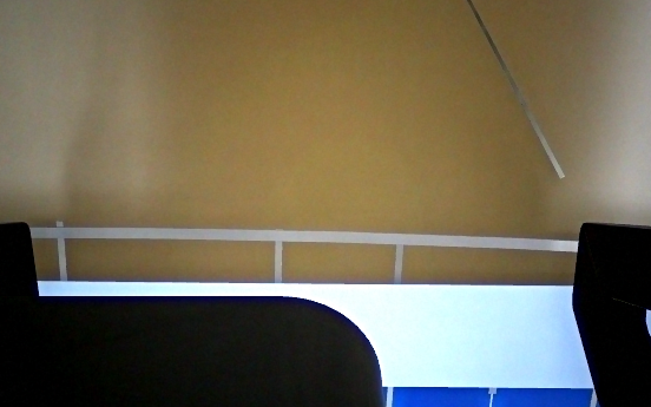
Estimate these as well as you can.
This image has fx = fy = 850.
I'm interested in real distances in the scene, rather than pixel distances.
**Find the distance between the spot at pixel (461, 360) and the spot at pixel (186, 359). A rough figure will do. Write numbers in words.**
eleven centimetres

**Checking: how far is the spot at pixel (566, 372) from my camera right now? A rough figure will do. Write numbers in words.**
fifteen centimetres

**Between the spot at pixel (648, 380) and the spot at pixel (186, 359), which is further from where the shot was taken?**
the spot at pixel (648, 380)

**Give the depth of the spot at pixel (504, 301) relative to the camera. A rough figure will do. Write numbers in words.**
fourteen centimetres

